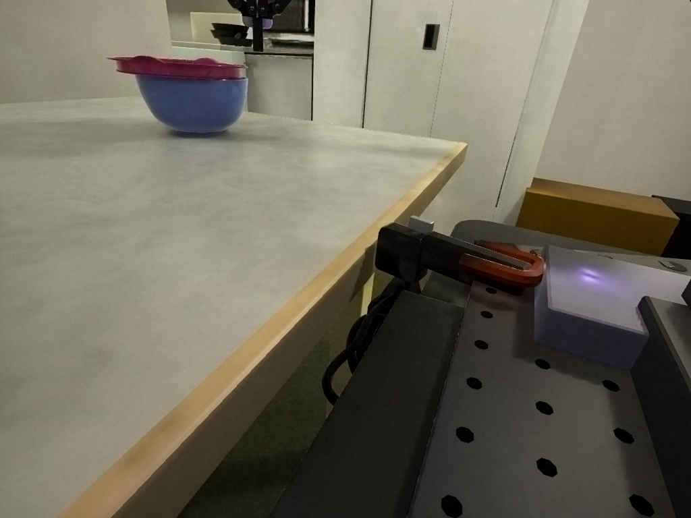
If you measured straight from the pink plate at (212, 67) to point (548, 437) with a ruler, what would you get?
I get 51.3 centimeters.
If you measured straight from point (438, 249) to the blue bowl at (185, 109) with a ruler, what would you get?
I get 41.7 centimeters.
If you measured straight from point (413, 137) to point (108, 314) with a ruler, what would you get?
I get 56.0 centimeters.
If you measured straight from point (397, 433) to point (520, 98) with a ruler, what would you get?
I get 188.0 centimeters.
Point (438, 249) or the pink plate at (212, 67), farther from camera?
The pink plate at (212, 67).
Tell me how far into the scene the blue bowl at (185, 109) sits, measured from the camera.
The depth is 48.3 centimeters.
